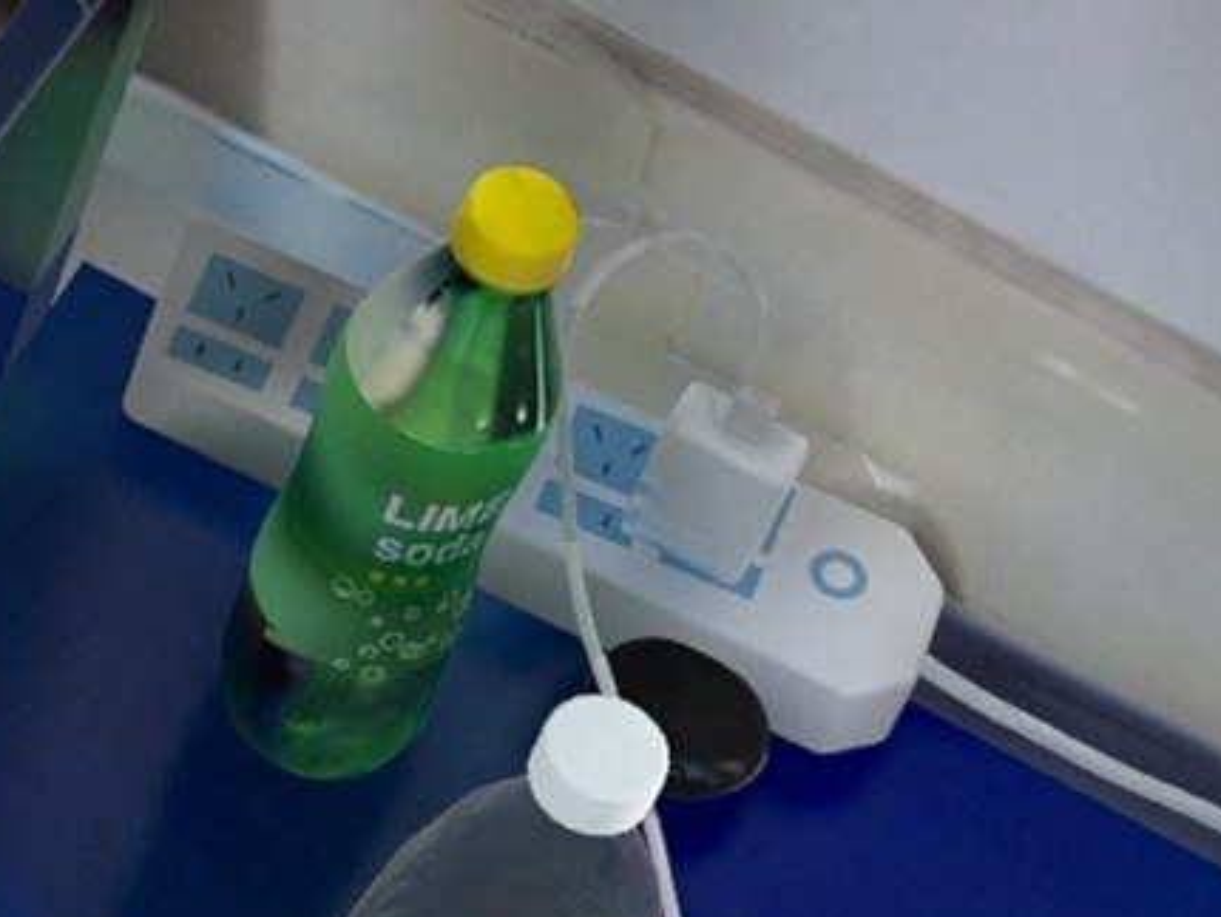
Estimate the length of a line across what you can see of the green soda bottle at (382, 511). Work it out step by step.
Physical size ~ 5.8 cm
Edge pixels: (292, 473), (482, 554)
Size in the image = sqrt((482 - 292)**2 + (554 - 473)**2) = 207 px
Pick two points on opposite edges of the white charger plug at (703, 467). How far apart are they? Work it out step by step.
Physical size ~ 4.0 cm
Edge pixels: (656, 443), (780, 506)
Size in the image = sqrt((780 - 656)**2 + (506 - 443)**2) = 139 px
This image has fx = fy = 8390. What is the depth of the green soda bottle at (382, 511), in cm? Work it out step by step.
Depth = focal length * physical size / size in the image = 8390 * 5.8 / 207 = 235.1 cm
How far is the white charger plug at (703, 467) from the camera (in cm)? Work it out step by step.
Depth = focal length * physical size / size in the image = 8390 * 4.0 / 139 = 241.4 cm
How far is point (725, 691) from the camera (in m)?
2.457
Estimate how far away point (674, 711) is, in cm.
244.5
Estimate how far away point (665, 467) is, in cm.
243.5
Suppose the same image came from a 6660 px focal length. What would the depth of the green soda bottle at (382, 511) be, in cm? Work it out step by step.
Depth = focal length * physical size / size in the image = 6660 * 5.8 / 207 = 186.6 cm
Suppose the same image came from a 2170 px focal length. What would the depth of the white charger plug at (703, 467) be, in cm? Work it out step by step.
Depth = focal length * physical size / size in the image = 2170 * 4.0 / 139 = 62.4 cm
